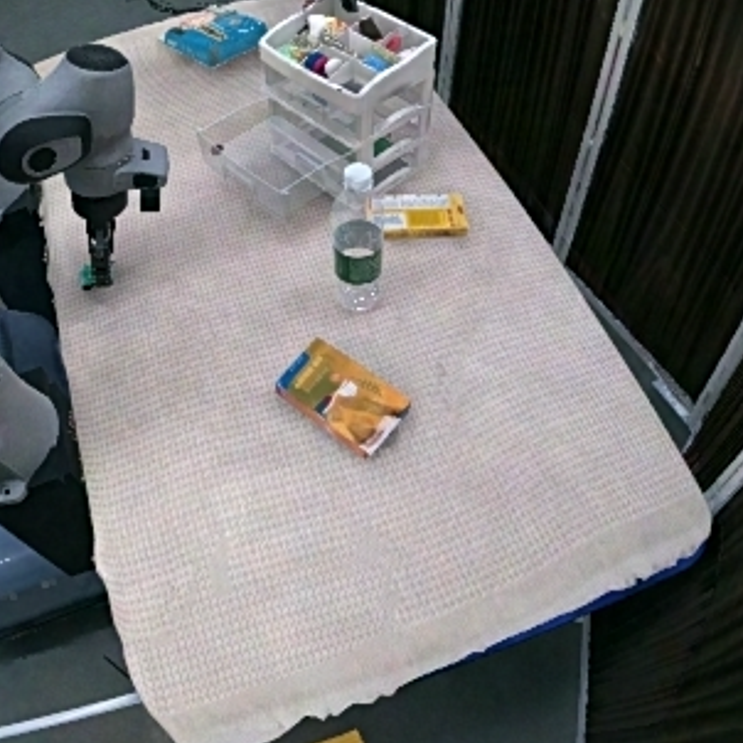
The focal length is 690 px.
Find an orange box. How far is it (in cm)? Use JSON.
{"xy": [321, 382], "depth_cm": 82.4}
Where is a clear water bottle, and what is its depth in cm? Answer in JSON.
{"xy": [362, 242], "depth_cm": 77.8}
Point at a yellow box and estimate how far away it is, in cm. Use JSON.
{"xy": [431, 212], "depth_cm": 97.2}
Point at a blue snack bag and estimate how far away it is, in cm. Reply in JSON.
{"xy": [225, 28], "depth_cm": 116.4}
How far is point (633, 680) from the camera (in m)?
1.046
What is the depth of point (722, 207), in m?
1.172
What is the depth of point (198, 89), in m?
1.143
